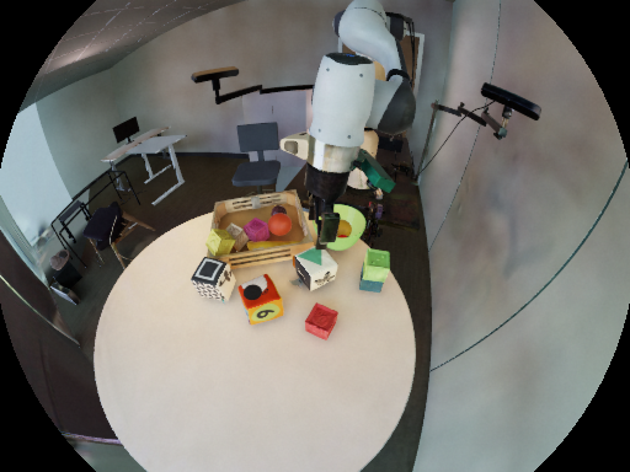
Query: Distance from camera to the green cube at (382,258): does it exceed 30 centimetres?
Result: yes
Query: depth of the yellow cube at (225,243)
A rough figure will do.
Result: Maybe 57 centimetres.
Query: Could you tell me how far apart the swivel chair at (247,176) and the green cube at (382,258) really are? A rough figure will do.
Result: About 169 centimetres, straight-line.
Query: From the camera's point of view, is the red cube at (325,316) more than 20 centimetres away?
Result: yes
